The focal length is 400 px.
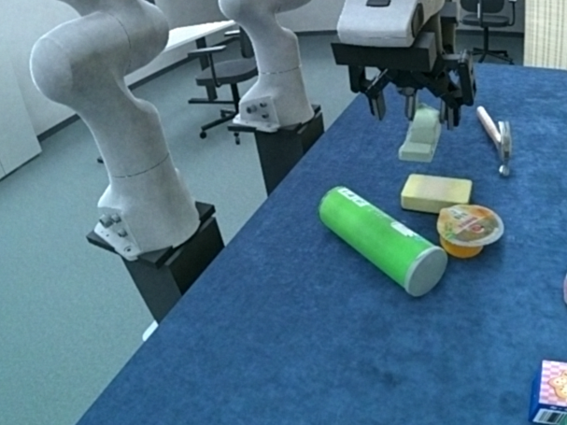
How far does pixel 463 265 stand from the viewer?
52.5cm

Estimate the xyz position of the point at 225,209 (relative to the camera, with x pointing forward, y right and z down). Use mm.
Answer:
(2130, -307, -13)

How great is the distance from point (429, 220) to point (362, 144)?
312mm

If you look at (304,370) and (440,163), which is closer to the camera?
(304,370)

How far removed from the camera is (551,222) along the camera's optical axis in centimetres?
54.8

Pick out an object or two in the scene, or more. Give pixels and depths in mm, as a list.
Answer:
- hammer (505, 143): 648 mm
- yellow sponge (418, 186): 652 mm
- orange jelly cup (469, 236): 515 mm
- green chips can (370, 227): 535 mm

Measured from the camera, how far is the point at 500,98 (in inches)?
38.46

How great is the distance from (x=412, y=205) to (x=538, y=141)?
39.3 centimetres

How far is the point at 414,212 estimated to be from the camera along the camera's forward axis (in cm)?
64.5

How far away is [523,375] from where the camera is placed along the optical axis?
0.367 metres

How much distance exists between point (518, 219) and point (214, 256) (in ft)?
1.774

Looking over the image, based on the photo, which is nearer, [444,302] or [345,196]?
[444,302]

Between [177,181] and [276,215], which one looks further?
[276,215]

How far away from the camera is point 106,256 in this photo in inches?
76.56

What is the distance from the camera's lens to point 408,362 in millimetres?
423

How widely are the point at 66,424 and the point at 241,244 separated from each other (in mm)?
1115

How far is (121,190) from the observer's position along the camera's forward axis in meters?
0.611

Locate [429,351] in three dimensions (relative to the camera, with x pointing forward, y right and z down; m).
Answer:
(0.428, 0.164, 0.165)
